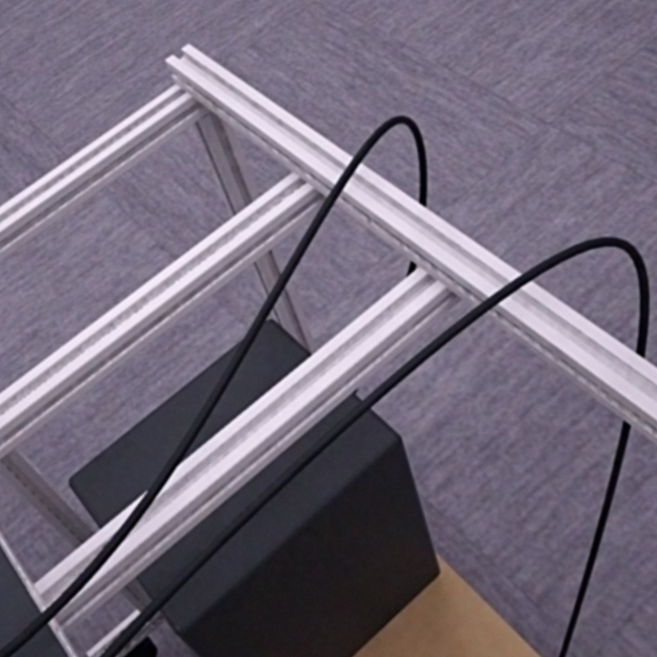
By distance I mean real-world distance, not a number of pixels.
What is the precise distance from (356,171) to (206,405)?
18.2cm

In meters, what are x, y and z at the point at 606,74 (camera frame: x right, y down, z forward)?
(0.391, -0.357, 1.349)

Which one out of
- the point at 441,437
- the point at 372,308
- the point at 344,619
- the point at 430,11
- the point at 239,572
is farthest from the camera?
the point at 430,11

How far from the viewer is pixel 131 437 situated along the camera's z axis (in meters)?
0.739

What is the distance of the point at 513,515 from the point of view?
1.015 m

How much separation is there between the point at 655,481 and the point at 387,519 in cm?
38.2

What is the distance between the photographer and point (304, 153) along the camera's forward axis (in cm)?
52.4

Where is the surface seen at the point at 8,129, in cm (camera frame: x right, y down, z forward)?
(-53.0, -32.9, 155.4)

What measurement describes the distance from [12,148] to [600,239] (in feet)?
4.290

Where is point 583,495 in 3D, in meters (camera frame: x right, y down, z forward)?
(0.261, 0.170, 1.013)

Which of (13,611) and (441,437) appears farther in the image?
(441,437)

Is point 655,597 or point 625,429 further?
point 655,597

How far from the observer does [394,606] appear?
0.870 metres

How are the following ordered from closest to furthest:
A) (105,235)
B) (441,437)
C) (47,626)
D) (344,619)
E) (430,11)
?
(47,626) → (344,619) → (441,437) → (105,235) → (430,11)

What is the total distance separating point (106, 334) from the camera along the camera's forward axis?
20.19 inches

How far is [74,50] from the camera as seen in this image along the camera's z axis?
64.75 inches

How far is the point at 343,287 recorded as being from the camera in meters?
1.227

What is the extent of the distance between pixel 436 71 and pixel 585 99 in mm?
226

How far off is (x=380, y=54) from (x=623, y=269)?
545 mm

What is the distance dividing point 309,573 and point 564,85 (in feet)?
2.926

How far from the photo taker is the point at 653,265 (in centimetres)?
115.4

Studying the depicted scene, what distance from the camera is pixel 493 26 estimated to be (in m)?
1.455

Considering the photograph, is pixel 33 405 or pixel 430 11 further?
pixel 430 11
